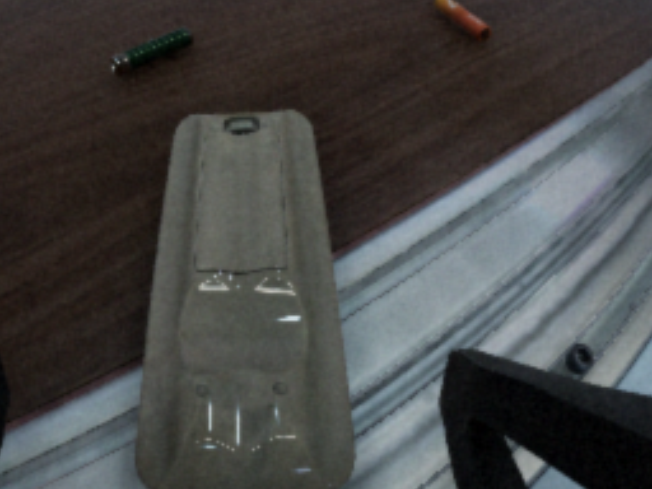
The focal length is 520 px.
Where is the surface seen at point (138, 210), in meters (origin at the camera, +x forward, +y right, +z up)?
(0.168, -0.064, 0.012)

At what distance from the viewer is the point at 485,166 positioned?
7.95 inches

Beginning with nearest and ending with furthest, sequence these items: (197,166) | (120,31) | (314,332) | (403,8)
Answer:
1. (314,332)
2. (197,166)
3. (120,31)
4. (403,8)

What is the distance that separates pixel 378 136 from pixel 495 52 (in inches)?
4.34

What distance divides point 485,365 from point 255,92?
0.557 feet

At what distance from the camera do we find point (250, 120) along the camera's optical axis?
0.170m

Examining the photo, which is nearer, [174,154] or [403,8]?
[174,154]

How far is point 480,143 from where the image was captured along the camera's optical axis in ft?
0.675

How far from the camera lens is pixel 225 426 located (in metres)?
0.101

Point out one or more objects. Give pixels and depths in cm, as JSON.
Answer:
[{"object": "green battery", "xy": [133, 62], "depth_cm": 21.6}, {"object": "remote control battery cover", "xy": [258, 233], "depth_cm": 13.4}, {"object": "beige remote control", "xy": [207, 426], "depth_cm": 10.0}]

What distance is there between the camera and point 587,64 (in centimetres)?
26.4

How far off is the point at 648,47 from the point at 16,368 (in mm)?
399

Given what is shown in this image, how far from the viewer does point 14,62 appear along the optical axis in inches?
8.94

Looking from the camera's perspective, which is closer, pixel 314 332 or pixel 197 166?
pixel 314 332

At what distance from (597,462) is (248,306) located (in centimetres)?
8.9

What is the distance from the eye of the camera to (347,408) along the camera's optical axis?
0.114m

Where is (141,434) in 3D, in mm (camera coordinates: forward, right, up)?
(105, -40, -43)

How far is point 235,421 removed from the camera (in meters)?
0.103
